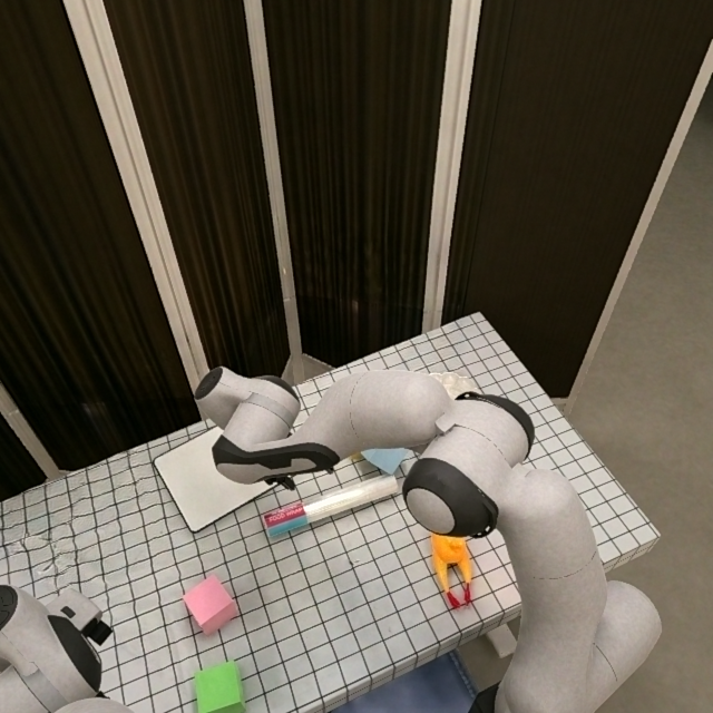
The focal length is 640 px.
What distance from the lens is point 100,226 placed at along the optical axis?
4.190ft

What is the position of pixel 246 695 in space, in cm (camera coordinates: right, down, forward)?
(-20.1, 62.0, 117.4)

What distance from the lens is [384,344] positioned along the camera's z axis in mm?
2114

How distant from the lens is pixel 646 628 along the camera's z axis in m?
0.87

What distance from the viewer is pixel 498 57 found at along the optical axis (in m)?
1.33

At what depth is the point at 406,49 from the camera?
54.04 inches

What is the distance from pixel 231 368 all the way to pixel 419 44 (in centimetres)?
96.0

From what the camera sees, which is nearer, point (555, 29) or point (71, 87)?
point (71, 87)

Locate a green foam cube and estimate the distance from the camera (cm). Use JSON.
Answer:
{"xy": [215, 693], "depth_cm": 111.5}

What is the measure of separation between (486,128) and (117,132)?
31.32 inches

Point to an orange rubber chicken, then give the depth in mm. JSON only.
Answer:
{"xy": [441, 549], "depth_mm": 1306}

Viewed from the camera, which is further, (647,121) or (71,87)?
(647,121)

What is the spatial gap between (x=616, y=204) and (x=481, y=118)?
465mm

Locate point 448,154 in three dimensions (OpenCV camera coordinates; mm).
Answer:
(213, -470, 1492)

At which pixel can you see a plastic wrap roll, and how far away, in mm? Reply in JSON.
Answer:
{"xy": [353, 497], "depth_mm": 1392}

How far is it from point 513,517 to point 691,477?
183.9cm

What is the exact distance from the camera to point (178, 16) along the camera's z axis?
120.6 cm

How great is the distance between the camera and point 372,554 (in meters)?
1.35

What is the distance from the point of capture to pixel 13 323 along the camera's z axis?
1551 millimetres

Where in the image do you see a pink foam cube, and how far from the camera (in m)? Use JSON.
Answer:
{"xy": [220, 611], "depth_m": 1.208}

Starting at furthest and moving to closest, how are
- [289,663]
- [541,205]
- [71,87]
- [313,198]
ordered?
[313,198] → [541,205] → [289,663] → [71,87]
